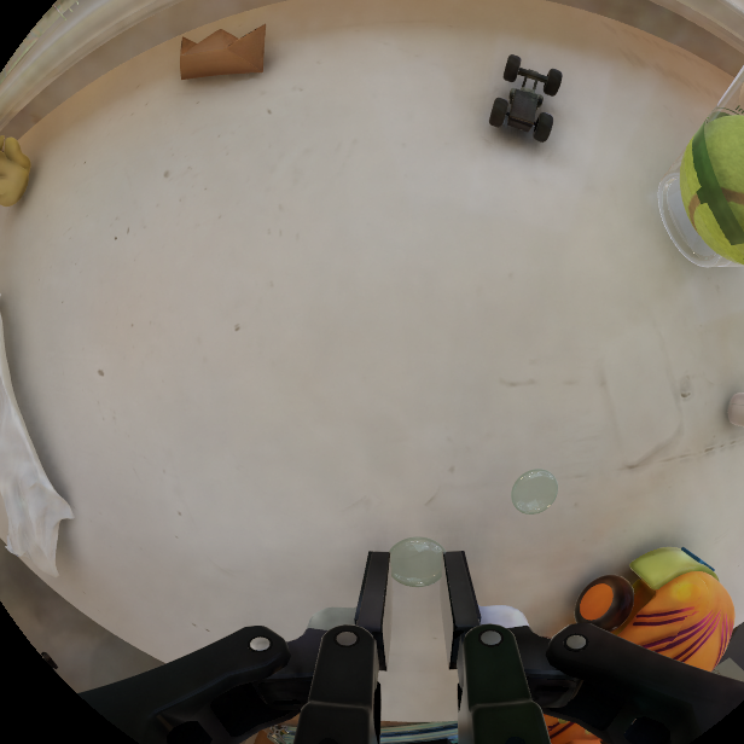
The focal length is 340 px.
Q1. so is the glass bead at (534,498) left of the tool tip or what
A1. nope

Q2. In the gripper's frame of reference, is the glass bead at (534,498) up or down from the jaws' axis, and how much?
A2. 2.2 cm up

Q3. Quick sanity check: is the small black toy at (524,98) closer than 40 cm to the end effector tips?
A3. yep

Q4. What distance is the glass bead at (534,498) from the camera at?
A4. about 10.8 cm

